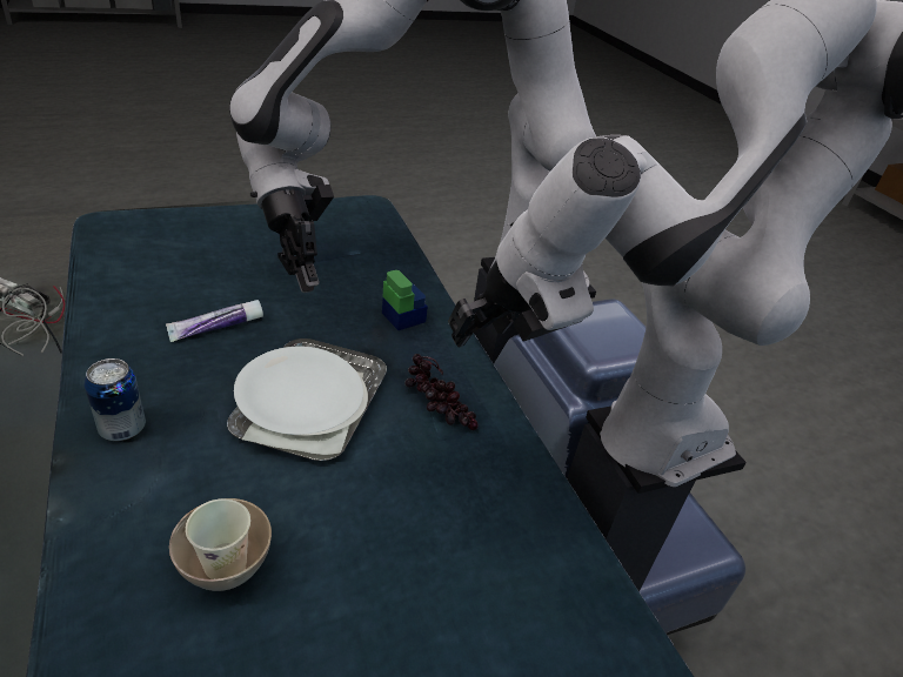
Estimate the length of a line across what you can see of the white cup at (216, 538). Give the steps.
Physical size: about 6.9 cm
Edge pixels: (188, 538), (248, 538)
Apparent size = 248 - 188 = 60 px
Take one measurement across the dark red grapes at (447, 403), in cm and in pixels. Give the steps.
Physical size: about 15.1 cm
Edge pixels: (413, 365), (471, 430)
Apparent size = sqrt((471 - 413)^2 + (430 - 365)^2) = 87 px
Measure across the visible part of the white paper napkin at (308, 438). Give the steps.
Physical size: about 14.9 cm
Edge pixels: (242, 438), (344, 439)
Apparent size = sqrt((344 - 242)^2 + (439 - 438)^2) = 102 px
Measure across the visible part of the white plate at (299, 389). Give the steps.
Physical size: about 20.5 cm
Edge pixels: (234, 390), (363, 390)
Apparent size = 363 - 234 = 129 px
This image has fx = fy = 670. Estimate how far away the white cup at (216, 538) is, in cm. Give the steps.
Depth = focal length * physical size / apparent size = 670 * 6.9 / 60 = 77.0 cm
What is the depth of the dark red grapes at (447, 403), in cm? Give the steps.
Depth = focal length * physical size / apparent size = 670 * 15.1 / 87 = 116.3 cm
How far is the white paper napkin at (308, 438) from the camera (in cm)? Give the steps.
Depth = focal length * physical size / apparent size = 670 * 14.9 / 102 = 97.9 cm
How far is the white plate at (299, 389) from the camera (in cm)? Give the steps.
Depth = focal length * physical size / apparent size = 670 * 20.5 / 129 = 106.5 cm
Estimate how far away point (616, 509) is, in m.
1.075
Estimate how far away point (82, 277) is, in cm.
130.4
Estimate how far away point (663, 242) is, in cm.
69.4
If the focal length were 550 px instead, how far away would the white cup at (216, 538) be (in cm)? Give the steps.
Depth = focal length * physical size / apparent size = 550 * 6.9 / 60 = 63.2 cm
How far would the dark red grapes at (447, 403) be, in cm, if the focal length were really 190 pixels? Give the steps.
Depth = focal length * physical size / apparent size = 190 * 15.1 / 87 = 33.0 cm
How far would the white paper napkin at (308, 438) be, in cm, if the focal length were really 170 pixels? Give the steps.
Depth = focal length * physical size / apparent size = 170 * 14.9 / 102 = 24.8 cm
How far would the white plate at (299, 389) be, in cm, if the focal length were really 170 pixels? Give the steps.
Depth = focal length * physical size / apparent size = 170 * 20.5 / 129 = 27.0 cm
